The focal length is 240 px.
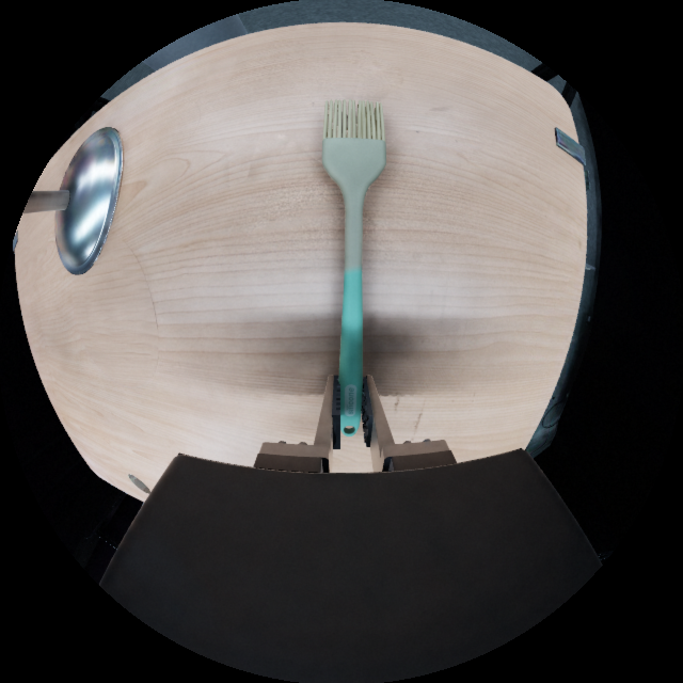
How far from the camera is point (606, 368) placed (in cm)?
55.6

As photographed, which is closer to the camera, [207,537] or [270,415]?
[207,537]

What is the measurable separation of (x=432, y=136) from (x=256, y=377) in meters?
0.194

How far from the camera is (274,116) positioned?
92 mm

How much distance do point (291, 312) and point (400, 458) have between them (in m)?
0.100

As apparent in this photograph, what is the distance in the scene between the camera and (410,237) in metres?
0.121

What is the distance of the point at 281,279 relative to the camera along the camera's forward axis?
0.428 ft

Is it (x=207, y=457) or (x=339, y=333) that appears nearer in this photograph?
(x=339, y=333)

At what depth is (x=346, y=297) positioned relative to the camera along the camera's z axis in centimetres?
11.6

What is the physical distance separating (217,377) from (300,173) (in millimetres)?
146

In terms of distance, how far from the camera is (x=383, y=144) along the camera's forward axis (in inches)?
3.37

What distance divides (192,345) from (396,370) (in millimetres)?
143

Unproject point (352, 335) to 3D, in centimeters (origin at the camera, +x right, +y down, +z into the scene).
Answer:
(0.6, -0.3, 12.2)

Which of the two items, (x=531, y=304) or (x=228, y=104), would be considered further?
(x=531, y=304)

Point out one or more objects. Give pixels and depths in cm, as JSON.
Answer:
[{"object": "teal handled basting brush", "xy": [355, 155], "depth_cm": 8.8}, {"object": "silver metal utensil stand", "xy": [99, 232], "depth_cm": 10.6}]

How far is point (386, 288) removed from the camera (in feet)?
0.433

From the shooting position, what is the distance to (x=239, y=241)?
0.122 m

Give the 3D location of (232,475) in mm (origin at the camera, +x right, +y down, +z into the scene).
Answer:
(-35, 43, 61)
